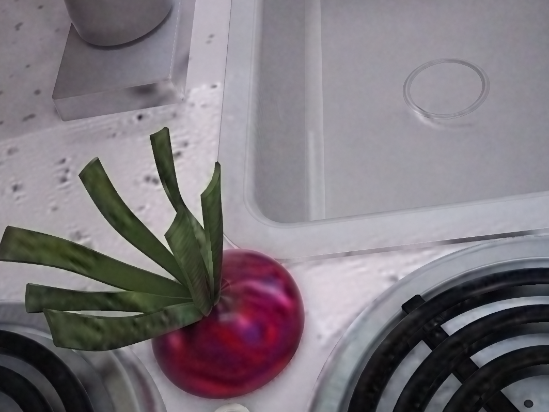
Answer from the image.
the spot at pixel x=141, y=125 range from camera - 29.4 cm.
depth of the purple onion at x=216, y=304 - 21.3 cm.
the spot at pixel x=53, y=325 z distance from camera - 15.1 cm.
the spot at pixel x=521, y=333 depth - 19.3 cm.
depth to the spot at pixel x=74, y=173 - 28.7 cm.
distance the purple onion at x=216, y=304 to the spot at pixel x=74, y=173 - 10.4 cm.
